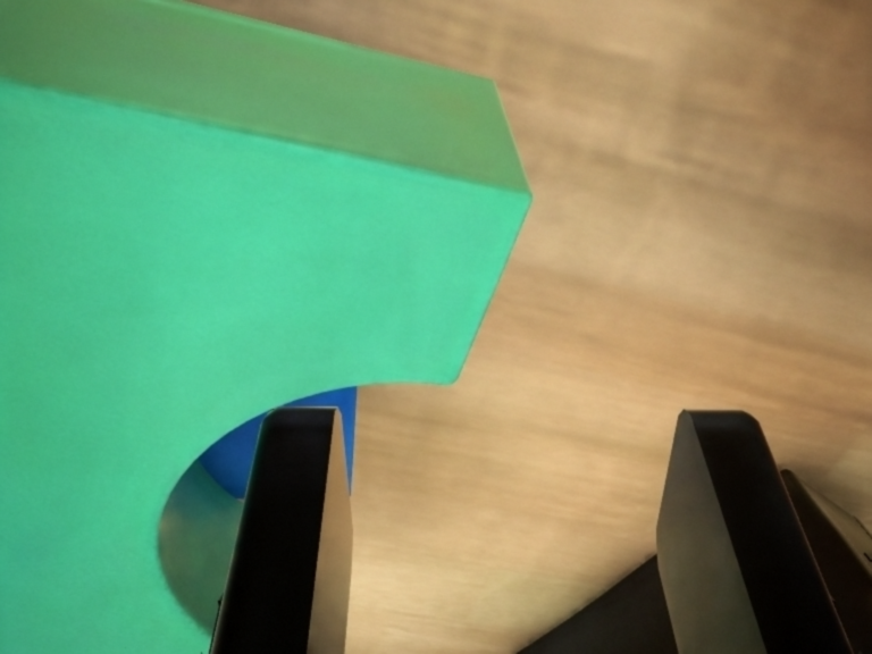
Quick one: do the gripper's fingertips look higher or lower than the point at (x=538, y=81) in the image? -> Lower.
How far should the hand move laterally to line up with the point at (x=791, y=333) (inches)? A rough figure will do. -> Right: 3 inches.
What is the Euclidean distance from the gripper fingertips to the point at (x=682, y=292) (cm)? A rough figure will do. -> 15 centimeters.
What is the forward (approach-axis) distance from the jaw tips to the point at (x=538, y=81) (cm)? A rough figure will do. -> 12 centimeters.
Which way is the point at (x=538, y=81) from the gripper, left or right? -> Right.
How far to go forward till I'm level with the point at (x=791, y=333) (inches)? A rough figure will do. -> 5 inches.
